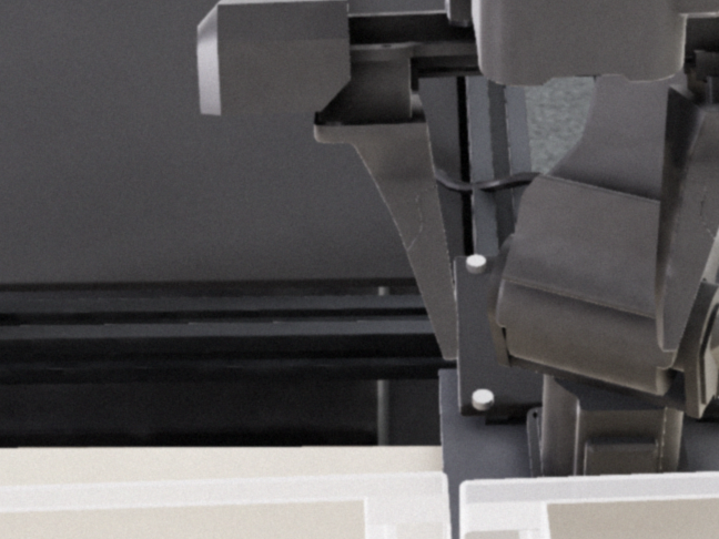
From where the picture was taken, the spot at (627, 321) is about 28.5 inches away.
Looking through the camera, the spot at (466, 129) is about 68.0 inches away.
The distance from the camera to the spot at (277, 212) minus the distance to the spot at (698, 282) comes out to 19.1 inches.
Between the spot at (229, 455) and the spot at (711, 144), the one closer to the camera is the spot at (711, 144).
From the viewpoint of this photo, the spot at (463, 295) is 36.1 inches away.
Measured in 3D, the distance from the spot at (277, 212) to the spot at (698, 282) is 19.9 inches.
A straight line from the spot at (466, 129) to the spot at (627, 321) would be 40.0 inches long.
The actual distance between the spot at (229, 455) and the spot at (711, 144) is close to 15.9 inches.
